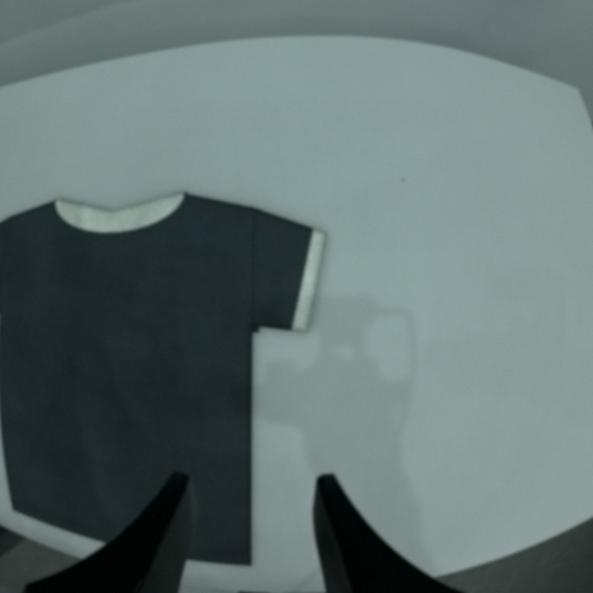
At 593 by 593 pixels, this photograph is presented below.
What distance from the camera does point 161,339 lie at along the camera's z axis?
0.318 metres

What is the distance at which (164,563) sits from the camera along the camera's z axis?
70mm

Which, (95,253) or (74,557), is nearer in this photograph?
(95,253)

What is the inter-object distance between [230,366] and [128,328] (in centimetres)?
10.7

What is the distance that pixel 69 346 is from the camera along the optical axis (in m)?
0.312

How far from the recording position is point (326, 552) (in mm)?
86

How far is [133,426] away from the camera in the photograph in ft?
1.015

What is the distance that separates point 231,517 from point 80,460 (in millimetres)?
169

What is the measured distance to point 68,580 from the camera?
0.046 meters

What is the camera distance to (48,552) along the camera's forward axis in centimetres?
93.8

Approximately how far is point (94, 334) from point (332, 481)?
0.302 meters

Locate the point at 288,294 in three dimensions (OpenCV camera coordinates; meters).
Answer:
(-0.008, -0.002, 0.328)

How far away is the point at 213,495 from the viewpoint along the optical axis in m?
0.307

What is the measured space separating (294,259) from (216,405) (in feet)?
0.517

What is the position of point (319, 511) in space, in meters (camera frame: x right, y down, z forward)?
(0.008, 0.068, 0.097)

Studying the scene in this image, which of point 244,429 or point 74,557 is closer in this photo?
point 244,429

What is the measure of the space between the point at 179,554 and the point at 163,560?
0.67 inches

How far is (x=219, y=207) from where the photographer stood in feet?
1.089

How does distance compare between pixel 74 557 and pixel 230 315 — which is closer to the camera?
pixel 230 315

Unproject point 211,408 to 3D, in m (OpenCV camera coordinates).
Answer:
(-0.078, 0.108, 0.315)

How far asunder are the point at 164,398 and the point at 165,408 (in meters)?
0.010
